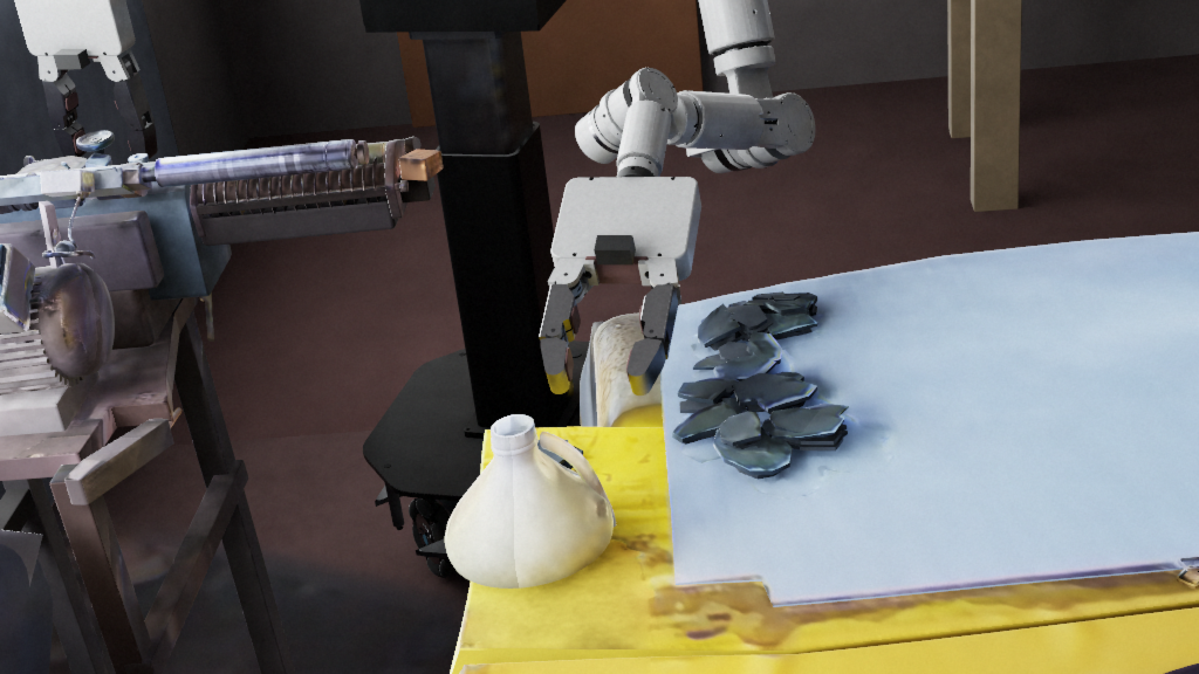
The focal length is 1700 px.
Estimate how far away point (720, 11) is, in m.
2.325
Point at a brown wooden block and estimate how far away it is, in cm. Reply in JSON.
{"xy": [416, 165], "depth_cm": 210.0}
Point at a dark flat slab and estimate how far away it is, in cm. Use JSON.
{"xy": [703, 391], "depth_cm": 184.2}
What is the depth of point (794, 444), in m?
1.744
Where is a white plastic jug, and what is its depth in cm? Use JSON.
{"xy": [527, 497], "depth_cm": 158.5}
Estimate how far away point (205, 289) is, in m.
2.188
